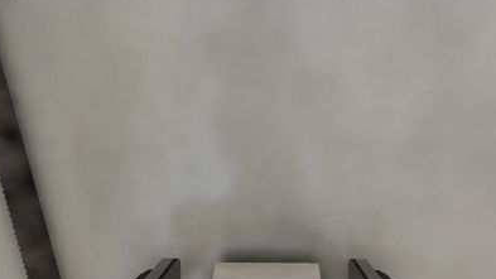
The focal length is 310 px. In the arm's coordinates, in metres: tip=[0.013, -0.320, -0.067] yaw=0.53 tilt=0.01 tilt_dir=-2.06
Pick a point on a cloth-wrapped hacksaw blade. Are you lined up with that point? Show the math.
Cloth-wrapped hacksaw blade: at (28, 224)
Spot straight below the gripper: (264, 268)
Offset right in the image ≈ -0.112 m
Offset up in the image ≈ 0.022 m
Image right, in the arm's axes = (cos(yaw), sin(yaw)) = (cos(0.53), sin(0.53)) = (0.863, 0.506)
Image up, in the arm's axes = (-sin(yaw), cos(yaw)) = (-0.506, 0.863)
Move = offset right × image right + offset up × image up = -0.112 × (0.863, 0.506) + 0.022 × (-0.506, 0.863) = (-0.108, -0.038) m
Target = tip + move = (0.013, -0.320) + (-0.108, -0.038) = (-0.095, -0.358) m
Distance to move = √((-0.108)² + (-0.038)²) = 0.114 m
Lined up (within 0.02 m)? 0.114 ≥ 0.02, so no
